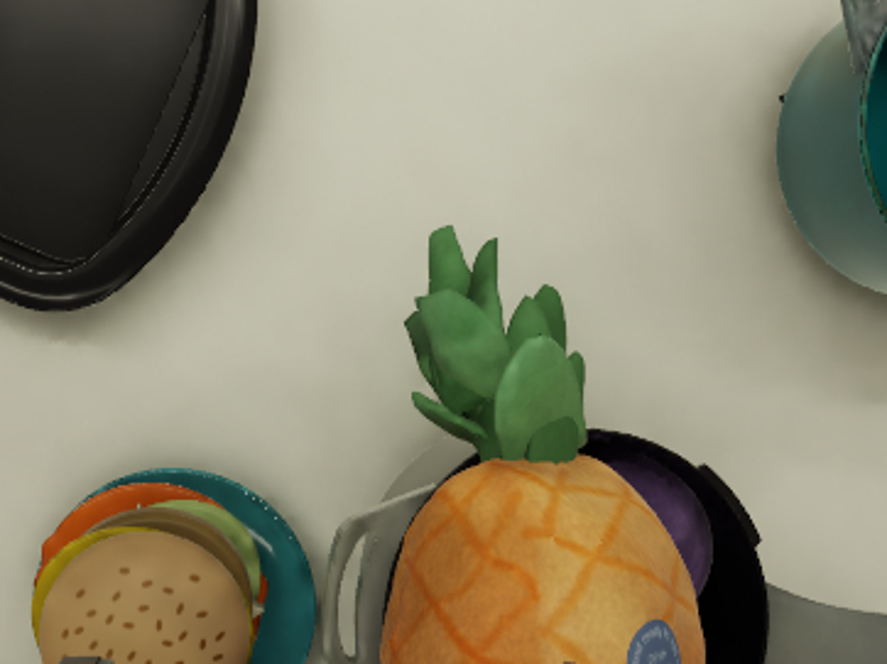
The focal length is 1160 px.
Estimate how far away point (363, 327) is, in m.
0.42
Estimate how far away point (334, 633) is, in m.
0.33
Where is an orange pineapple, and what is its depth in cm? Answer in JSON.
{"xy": [491, 591], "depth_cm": 27.3}
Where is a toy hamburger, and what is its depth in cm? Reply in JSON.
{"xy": [180, 657], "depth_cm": 35.3}
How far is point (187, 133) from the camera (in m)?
0.38
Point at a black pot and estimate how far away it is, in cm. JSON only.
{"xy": [738, 640], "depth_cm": 35.3}
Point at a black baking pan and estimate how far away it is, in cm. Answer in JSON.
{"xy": [67, 57], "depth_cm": 41.1}
